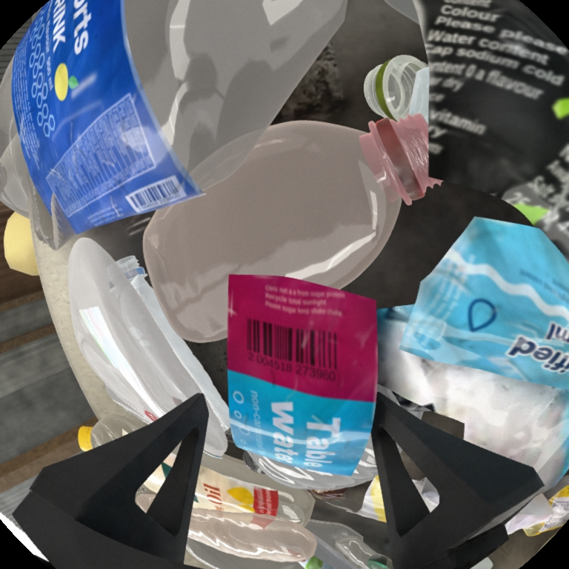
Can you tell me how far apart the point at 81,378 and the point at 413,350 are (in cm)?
30.6

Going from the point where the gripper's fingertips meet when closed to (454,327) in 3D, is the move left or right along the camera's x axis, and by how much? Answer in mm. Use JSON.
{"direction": "right", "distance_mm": 44}

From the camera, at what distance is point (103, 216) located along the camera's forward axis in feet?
0.407

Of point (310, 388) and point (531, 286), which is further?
point (310, 388)

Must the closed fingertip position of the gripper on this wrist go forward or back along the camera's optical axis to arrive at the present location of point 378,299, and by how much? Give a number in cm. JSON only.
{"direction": "forward", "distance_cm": 2.0}

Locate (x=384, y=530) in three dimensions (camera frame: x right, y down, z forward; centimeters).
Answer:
(10.5, 25.7, 16.2)

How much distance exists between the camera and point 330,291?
0.090 meters

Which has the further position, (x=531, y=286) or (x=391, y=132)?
(x=391, y=132)

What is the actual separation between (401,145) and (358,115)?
6.2 centimetres

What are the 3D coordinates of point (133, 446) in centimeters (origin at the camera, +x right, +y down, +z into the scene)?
(-4.2, 4.5, 5.1)

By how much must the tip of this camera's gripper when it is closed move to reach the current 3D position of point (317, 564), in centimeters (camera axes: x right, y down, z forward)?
(2.5, 17.1, 1.1)

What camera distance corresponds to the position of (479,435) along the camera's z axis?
0.227ft

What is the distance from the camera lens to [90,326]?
0.513 ft

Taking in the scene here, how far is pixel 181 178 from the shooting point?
8.9 cm

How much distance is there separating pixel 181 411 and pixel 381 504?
0.120m

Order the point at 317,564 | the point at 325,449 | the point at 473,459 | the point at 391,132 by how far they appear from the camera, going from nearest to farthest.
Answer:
1. the point at 473,459
2. the point at 391,132
3. the point at 325,449
4. the point at 317,564

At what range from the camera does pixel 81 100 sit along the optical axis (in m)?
0.058

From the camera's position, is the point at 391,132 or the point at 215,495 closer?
the point at 391,132

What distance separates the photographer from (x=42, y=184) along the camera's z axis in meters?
0.106

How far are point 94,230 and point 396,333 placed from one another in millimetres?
225

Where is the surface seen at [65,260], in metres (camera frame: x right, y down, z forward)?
(-0.193, -0.021, 0.165)

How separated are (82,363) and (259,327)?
24.4cm

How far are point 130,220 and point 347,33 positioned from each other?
0.199m

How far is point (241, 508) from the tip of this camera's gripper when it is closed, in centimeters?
13.7

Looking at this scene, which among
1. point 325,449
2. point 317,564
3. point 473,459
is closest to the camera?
point 473,459

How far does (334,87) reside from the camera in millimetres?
103

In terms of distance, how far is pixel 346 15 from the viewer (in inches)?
2.73
